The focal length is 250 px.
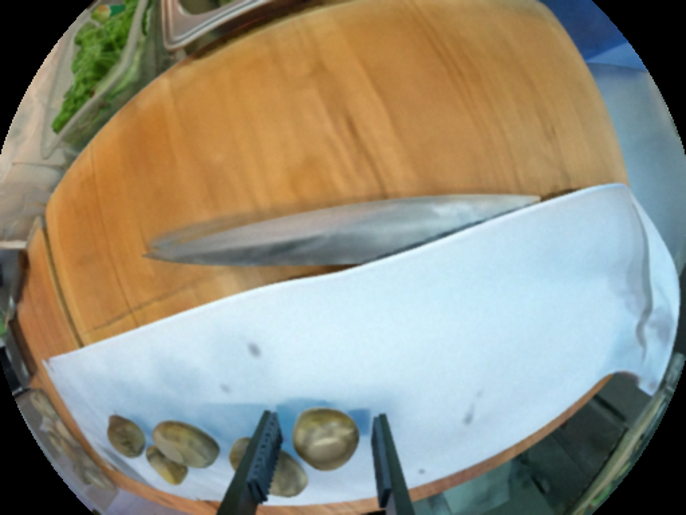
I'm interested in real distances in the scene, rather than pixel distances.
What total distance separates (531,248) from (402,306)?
68 millimetres

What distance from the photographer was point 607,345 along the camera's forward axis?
0.119m

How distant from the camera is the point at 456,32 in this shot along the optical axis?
0.292 feet

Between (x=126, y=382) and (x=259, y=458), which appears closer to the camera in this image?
(x=259, y=458)

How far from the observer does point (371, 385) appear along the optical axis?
0.381 ft

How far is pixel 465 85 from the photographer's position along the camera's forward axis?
0.095 meters

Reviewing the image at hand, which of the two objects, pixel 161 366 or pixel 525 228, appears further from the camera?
pixel 161 366

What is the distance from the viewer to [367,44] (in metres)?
0.092

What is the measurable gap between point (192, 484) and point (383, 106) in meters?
0.342

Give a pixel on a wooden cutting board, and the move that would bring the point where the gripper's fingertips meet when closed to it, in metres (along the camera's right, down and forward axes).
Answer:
[78,344], offset (-0.222, -0.018, 0.005)

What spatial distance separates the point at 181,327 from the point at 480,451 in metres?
0.226

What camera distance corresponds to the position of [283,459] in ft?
0.359

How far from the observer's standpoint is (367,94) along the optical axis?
97 mm

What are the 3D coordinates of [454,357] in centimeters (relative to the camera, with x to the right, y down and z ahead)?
(5.9, 5.3, 11.4)

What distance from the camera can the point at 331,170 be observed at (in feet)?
0.335

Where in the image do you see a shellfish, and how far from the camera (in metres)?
(332, 447), 0.098 metres

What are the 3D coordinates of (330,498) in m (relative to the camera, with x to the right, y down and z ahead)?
(-0.011, 0.199, 0.135)

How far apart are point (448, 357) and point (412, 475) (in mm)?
114
